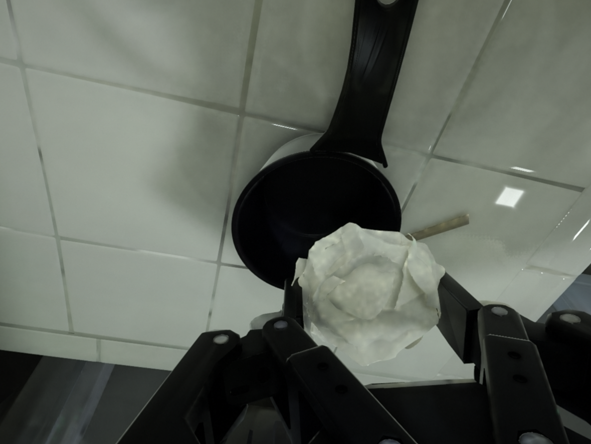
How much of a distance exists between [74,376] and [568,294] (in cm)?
163.3

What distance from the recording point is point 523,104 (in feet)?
0.648

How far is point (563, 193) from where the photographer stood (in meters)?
0.232

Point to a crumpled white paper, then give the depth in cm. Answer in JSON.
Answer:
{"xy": [386, 274], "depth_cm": 13.4}

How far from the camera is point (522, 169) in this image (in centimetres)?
22.1

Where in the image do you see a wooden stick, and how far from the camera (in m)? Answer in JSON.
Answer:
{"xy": [448, 223], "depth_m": 0.242}

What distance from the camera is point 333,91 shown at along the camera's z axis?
192 mm

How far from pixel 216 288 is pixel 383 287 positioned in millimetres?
177

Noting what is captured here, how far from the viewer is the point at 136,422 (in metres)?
0.082

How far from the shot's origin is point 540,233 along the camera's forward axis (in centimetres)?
25.1

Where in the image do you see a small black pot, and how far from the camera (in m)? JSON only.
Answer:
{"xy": [270, 219], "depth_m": 0.236}

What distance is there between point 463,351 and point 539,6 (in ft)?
0.528

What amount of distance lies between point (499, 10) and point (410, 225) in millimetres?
127

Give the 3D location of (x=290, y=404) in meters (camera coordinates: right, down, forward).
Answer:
(-0.001, 0.049, 0.099)

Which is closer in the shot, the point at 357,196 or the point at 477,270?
the point at 357,196

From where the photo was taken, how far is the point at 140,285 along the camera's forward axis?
27.8 centimetres

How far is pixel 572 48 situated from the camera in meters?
0.181

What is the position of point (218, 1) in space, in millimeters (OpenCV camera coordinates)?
(-35, -101, 168)

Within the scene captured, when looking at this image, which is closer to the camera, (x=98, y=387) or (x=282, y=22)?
(x=282, y=22)

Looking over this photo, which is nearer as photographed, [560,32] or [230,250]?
[560,32]
